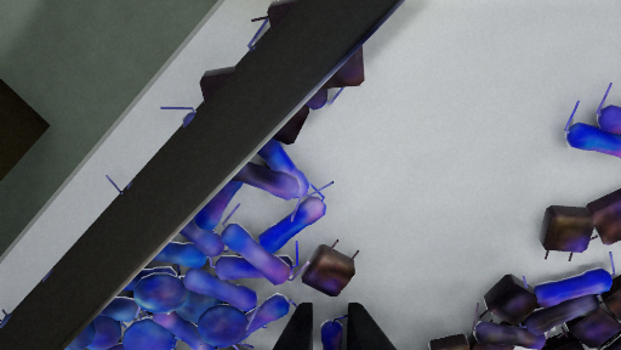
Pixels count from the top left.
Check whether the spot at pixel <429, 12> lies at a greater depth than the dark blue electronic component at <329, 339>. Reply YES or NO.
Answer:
NO
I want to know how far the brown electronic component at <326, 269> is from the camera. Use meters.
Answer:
I'd say 0.147m.
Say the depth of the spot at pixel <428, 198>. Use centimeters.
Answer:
The camera is 14.4cm from the spot at pixel <428, 198>.
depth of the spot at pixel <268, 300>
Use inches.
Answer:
6.0in, roughly.
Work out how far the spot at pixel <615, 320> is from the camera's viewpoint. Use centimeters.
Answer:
Its depth is about 15.4cm.
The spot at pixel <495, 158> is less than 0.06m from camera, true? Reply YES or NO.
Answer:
NO
